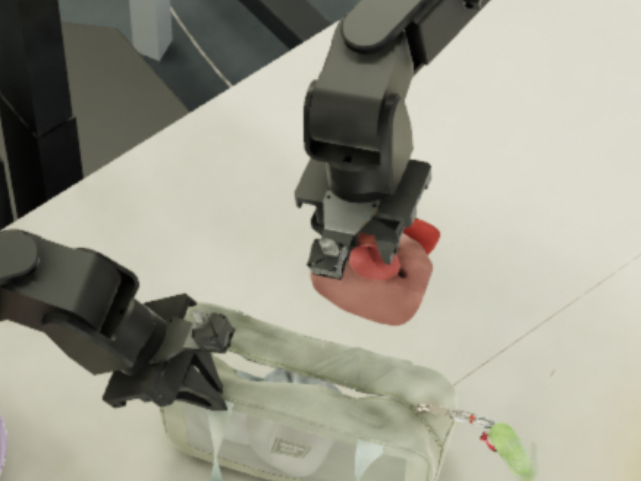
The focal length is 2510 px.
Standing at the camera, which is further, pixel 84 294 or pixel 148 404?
pixel 148 404

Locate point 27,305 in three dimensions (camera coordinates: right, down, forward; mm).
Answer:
(-245, 55, 2113)

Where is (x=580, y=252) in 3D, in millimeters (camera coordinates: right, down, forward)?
(255, 12, 2466)

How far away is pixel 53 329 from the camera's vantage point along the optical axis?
2.113 m

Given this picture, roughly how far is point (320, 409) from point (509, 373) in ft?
0.896

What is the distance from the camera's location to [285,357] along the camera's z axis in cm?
224.0

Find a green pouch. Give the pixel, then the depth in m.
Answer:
[389,434], 2.191 m

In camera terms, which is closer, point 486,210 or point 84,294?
point 84,294

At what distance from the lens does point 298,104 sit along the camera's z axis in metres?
2.549

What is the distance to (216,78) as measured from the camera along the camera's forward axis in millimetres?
3489

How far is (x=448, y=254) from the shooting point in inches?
96.98

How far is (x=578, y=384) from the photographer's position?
94.19 inches

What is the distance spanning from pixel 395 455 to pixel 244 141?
1.491 feet

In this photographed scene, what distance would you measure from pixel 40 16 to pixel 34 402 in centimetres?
42.2

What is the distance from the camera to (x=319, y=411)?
219.4 centimetres

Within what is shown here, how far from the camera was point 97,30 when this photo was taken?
3227 mm

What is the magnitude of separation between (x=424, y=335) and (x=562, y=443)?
6.78 inches

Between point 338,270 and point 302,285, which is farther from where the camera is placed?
point 302,285
